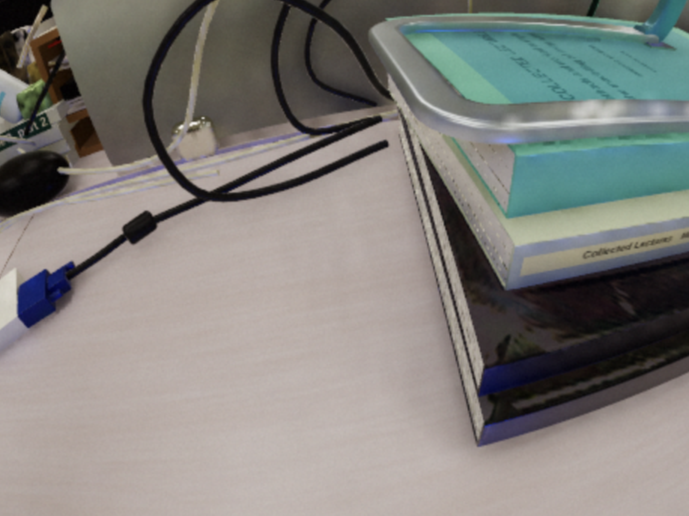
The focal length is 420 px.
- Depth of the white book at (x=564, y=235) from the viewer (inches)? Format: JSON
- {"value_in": 4.7}
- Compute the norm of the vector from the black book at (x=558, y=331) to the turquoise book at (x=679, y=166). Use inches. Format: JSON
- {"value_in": 3.2}
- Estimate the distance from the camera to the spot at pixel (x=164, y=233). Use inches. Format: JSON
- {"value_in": 10.6}
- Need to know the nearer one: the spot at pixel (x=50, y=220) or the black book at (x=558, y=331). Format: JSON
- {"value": "black book at (x=558, y=331)"}
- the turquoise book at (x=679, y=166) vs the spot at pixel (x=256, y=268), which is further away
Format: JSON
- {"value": "spot at pixel (x=256, y=268)"}
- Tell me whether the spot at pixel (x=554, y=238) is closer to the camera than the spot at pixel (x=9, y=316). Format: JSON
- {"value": true}
